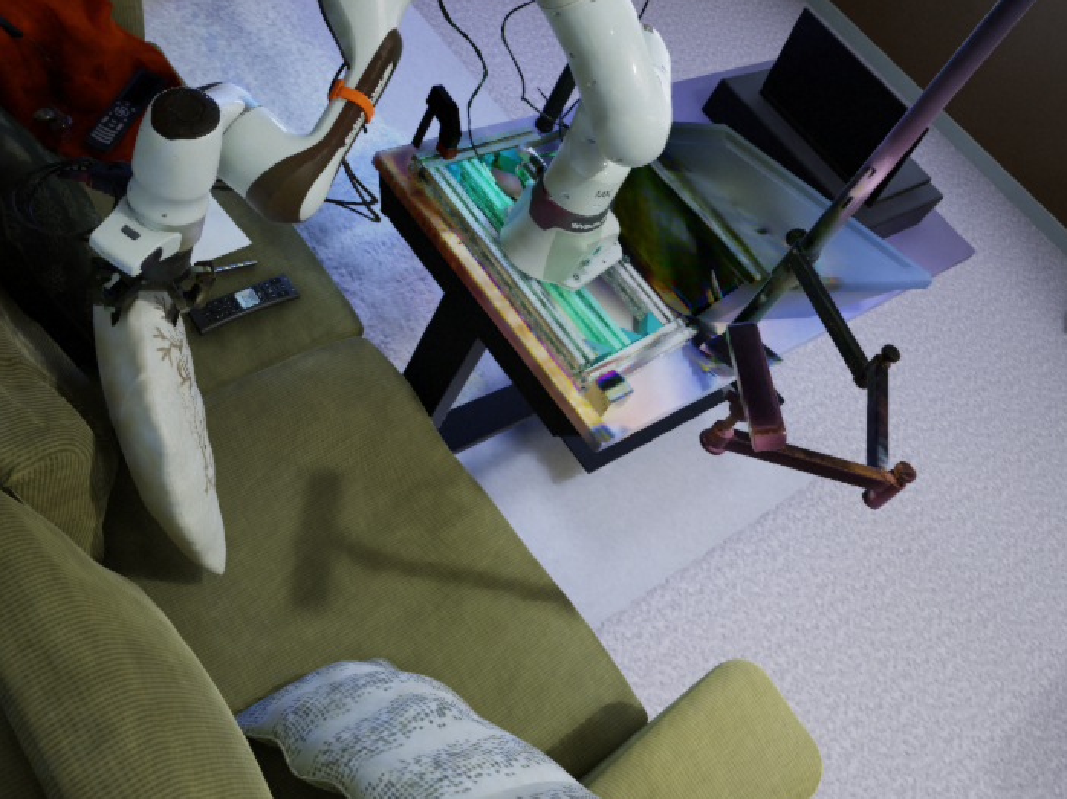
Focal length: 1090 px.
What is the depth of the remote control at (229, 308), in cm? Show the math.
True size ≈ 19.1 cm
Edges: (192, 323), (291, 285)
Apparent size = √((291 − 192)² + (323 − 285)²) = 106 px
Distance = focal length × true size ÷ apparent size = 1090 × 19.1 ÷ 106 = 196.4 cm
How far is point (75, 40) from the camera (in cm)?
199.2
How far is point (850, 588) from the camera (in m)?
2.63
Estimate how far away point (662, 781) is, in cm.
134.2
